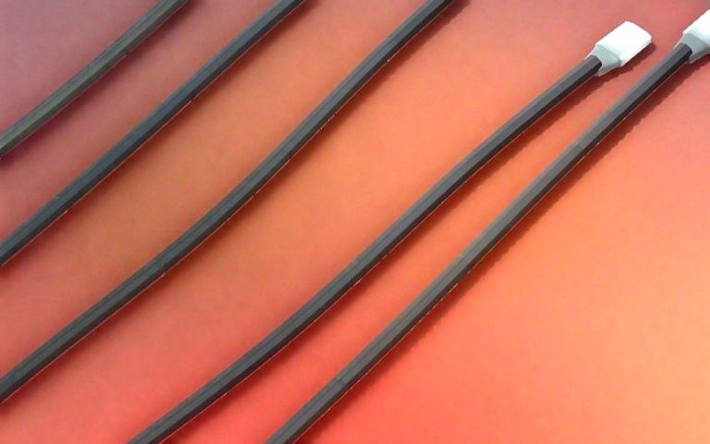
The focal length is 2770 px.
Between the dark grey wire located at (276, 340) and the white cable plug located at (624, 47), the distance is 11.6 cm.
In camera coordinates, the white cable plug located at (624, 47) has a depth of 63.9 cm.
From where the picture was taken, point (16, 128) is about 62.5 cm away.
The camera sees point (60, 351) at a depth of 58.5 cm.
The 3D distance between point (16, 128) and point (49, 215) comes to 2.7 cm.
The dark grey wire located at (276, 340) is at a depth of 58.4 cm.
